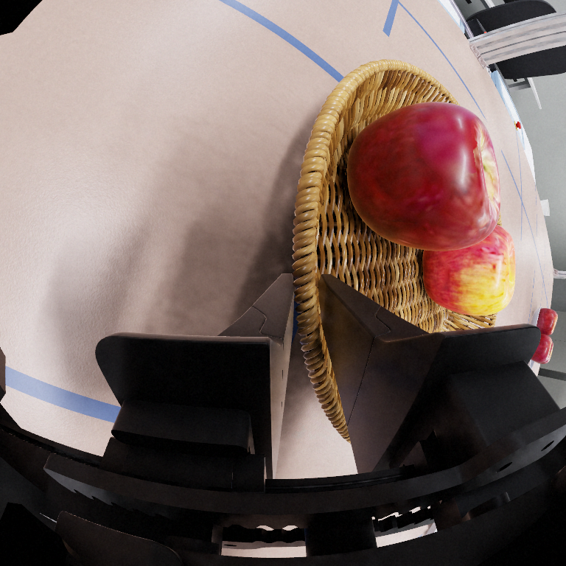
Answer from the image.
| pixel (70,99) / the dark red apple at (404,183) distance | 15.2 centimeters |
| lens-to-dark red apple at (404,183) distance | 10.0 centimeters |
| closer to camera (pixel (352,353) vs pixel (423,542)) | pixel (423,542) |
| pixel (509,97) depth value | 73.0 centimeters |
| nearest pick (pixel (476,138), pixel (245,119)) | pixel (476,138) |
